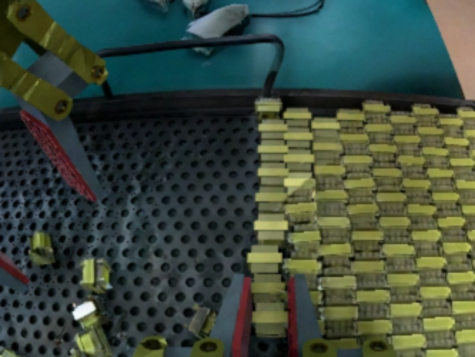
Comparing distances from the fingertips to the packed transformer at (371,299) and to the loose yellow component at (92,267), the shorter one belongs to the packed transformer.
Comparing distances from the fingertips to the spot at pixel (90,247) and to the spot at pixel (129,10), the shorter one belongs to the spot at pixel (90,247).
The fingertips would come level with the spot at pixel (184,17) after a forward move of 208 mm.
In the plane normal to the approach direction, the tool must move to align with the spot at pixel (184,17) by 82 mm to the left and 159 mm up.
